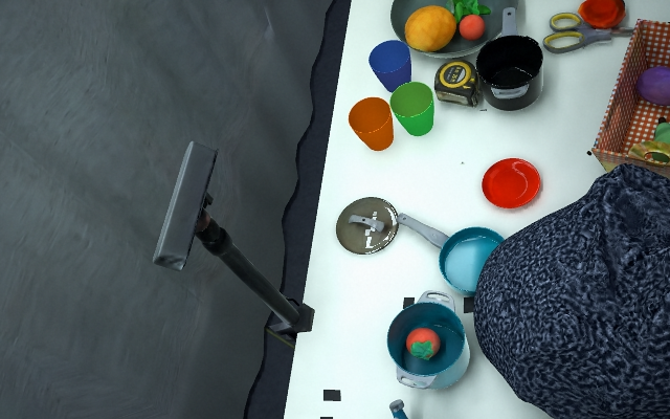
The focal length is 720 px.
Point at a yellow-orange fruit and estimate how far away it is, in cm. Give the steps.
Pixel: (439, 25)
Opposite edges: (421, 8), (451, 38)
Span in the image = √((451 - 421)² + (38 - 8)²) = 42 px
Real span ≈ 8.1 cm
Depth = focal length × real span / span in the image = 720 × 8.1 / 42 = 138.9 cm
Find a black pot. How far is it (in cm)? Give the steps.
Pixel: (520, 61)
Opposite edges: (509, 7), (509, 110)
Span in the image = 110 - 7 = 103 px
Real span ≈ 19.5 cm
Depth = focal length × real span / span in the image = 720 × 19.5 / 103 = 136.3 cm
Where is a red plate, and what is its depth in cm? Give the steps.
Pixel: (515, 191)
Opposite edges: (481, 183), (539, 183)
Span in the image = 539 - 481 = 58 px
Real span ≈ 9.5 cm
Depth = focal length × real span / span in the image = 720 × 9.5 / 58 = 117.9 cm
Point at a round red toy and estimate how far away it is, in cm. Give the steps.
Pixel: (427, 340)
Opposite edges: (409, 334), (436, 352)
Span in the image = √((436 - 409)² + (352 - 334)²) = 32 px
Real span ≈ 4.8 cm
Depth = focal length × real span / span in the image = 720 × 4.8 / 32 = 108.0 cm
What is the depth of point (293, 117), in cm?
230.5
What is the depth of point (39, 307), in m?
1.255
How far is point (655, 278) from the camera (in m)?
0.873
